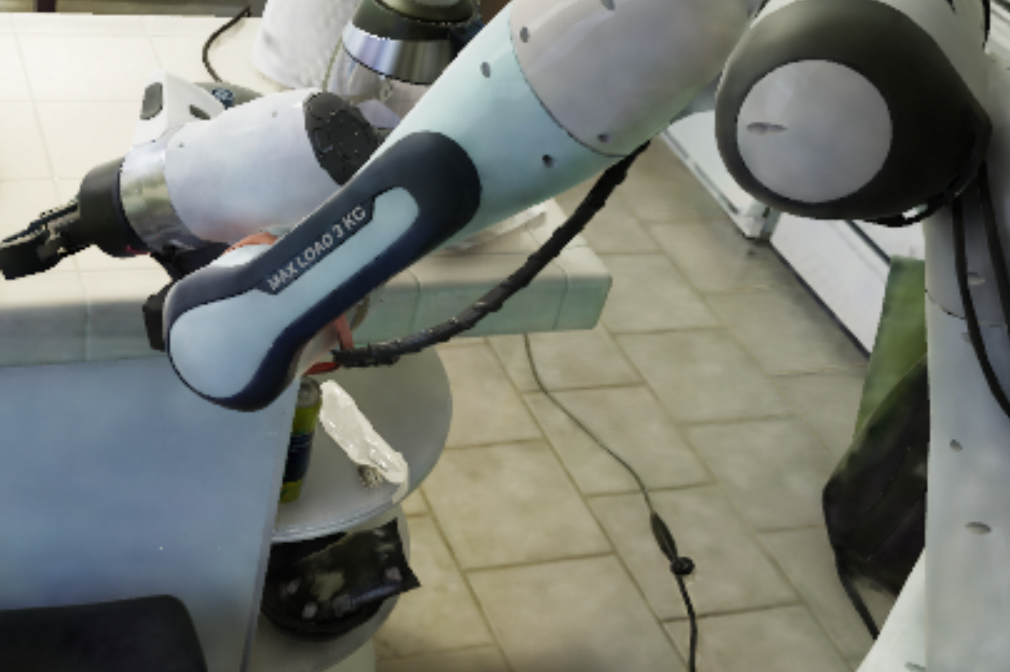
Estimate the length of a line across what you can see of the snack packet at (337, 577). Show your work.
Actual span: about 17.3 cm
Opposite edges: (280, 598), (404, 553)
Span in pixels = sqrt((404 - 280)^2 + (598 - 553)^2) = 132 px
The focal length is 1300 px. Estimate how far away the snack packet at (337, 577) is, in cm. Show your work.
Depth = focal length * actual span / span in pixels = 1300 * 17.3 / 132 = 170.4 cm
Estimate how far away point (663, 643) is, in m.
2.19
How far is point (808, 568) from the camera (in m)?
2.38
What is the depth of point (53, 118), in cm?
133.5
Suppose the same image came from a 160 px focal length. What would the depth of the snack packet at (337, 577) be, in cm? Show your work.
Depth = focal length * actual span / span in pixels = 160 * 17.3 / 132 = 21.0 cm
